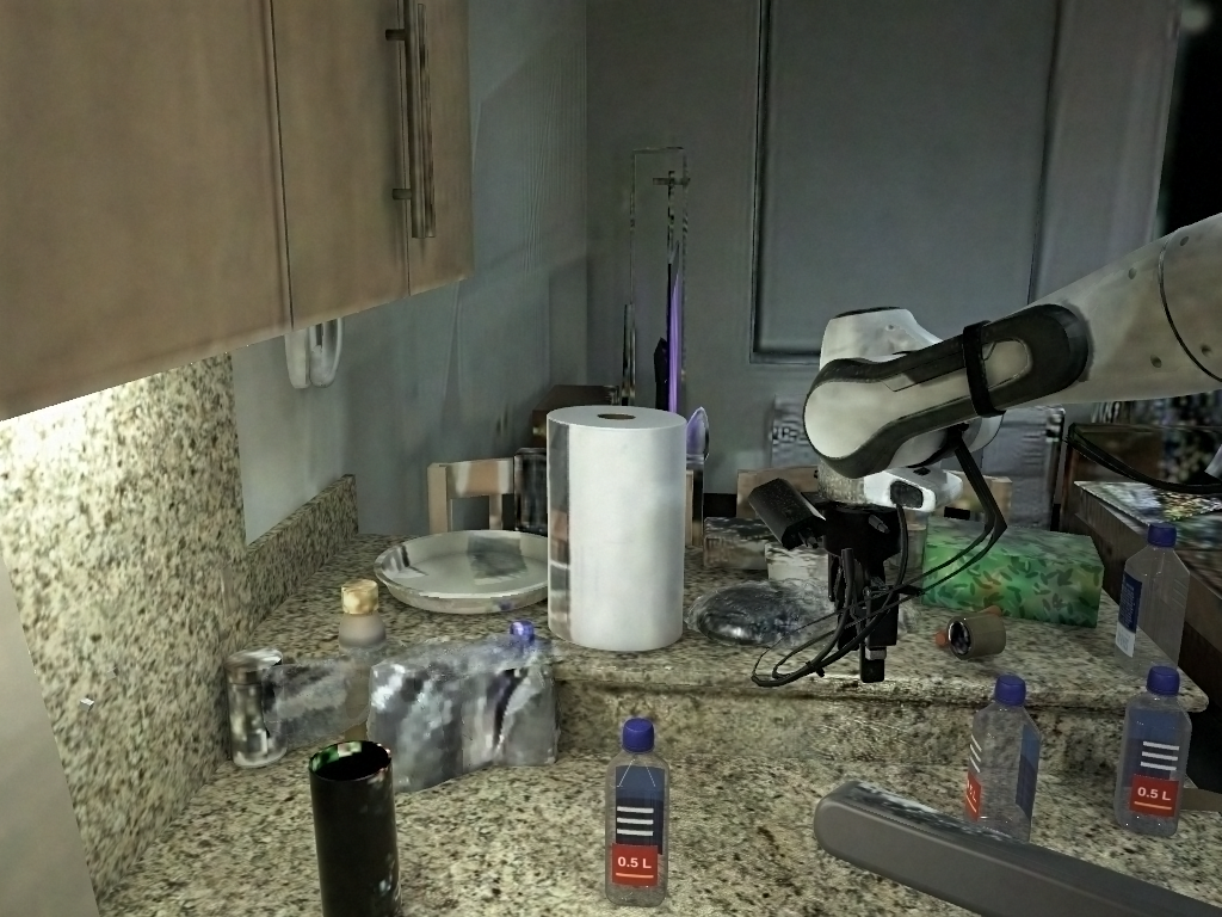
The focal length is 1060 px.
the wall cupboard door near 349,195 / the blue capped water bottle near 1147,585 distance (m): 0.99
the paper towel roll near 593,551 breadth (m): 0.17
the paper towel roll near 593,551 len (m): 0.31
real distance the round dish near 488,579 to the black cup near 358,771 (m): 0.56
